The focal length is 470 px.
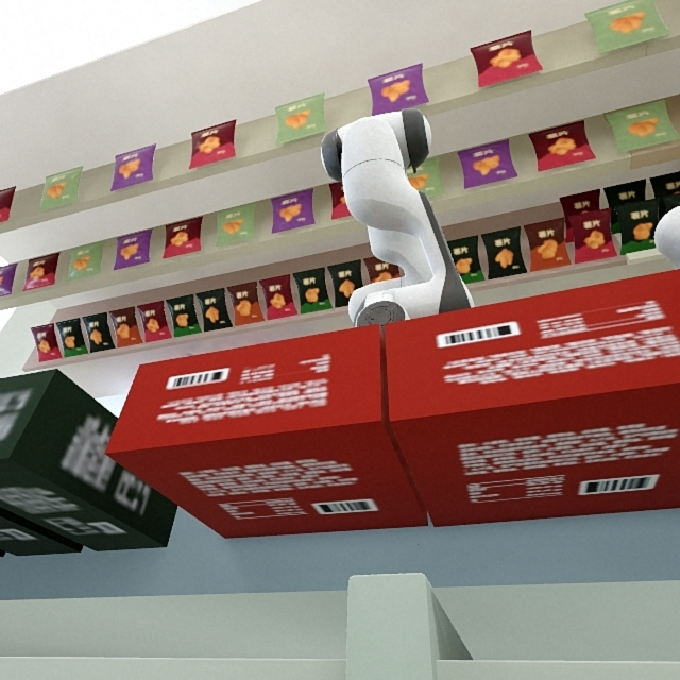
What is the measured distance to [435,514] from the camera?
55.4cm

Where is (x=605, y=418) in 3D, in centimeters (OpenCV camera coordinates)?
(21.7, 6.4, 38.6)

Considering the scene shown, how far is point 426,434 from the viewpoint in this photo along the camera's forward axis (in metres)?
0.412

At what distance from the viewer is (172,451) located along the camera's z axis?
45.9cm

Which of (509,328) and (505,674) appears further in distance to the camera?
(509,328)

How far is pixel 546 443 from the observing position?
1.377 feet

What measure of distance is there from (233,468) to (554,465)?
0.317 meters

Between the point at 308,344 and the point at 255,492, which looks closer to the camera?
the point at 308,344

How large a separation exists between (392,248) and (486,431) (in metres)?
0.632

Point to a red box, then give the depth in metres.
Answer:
(341, 466), 0.471 metres

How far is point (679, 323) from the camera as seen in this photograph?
0.377 meters

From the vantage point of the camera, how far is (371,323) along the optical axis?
646 millimetres

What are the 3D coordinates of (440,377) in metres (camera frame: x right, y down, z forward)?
(0.088, 0.033, 0.411)

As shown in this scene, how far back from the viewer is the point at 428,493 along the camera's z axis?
50.8 cm

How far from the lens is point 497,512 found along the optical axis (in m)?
0.544

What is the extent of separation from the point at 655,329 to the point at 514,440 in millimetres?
144

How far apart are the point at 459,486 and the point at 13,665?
391mm
